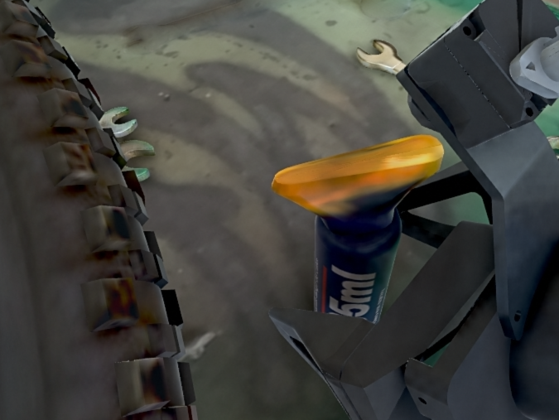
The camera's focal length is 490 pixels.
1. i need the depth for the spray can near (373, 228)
about 0.187 m
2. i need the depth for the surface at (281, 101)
about 0.379 m
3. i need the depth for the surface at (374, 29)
about 0.431 m
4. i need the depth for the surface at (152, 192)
about 0.329 m
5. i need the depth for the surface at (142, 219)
about 0.140 m
